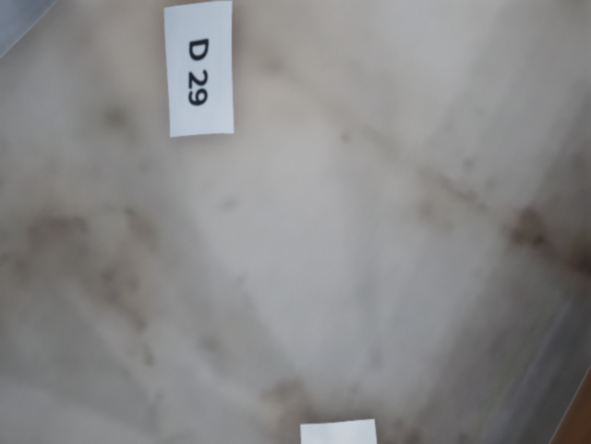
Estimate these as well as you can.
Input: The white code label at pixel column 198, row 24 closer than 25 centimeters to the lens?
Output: Yes.
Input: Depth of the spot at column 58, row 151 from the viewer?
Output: 17.1 centimeters.
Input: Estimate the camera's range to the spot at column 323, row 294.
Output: 17.2 centimeters.
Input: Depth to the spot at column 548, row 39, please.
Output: 16.9 centimeters.
